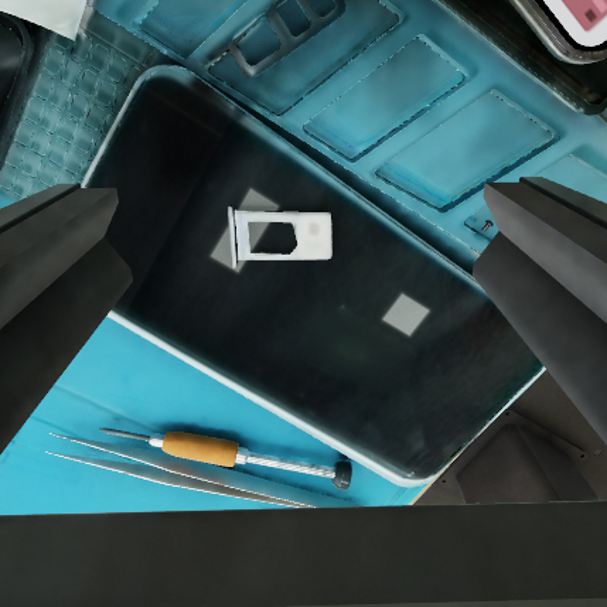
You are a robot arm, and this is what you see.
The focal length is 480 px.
Going straight from the orange handled screwdriver at (229, 449) to the silver tweezers at (198, 476) covers 1.8 cm.
Going straight from the spot at pixel (292, 258) to the black phone at (355, 382) covers 5.2 cm.
Going straight from the spot at pixel (99, 340) to the white sim tray at (317, 221) covers 9.3 cm.
